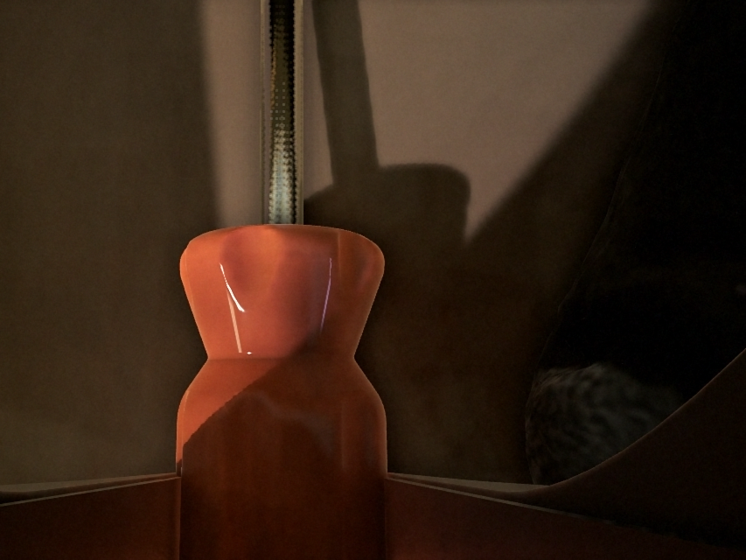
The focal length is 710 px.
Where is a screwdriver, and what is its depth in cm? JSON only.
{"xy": [283, 476], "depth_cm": 8.7}
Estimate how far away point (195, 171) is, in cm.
12.7
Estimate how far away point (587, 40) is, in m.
0.109
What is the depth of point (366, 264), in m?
0.098
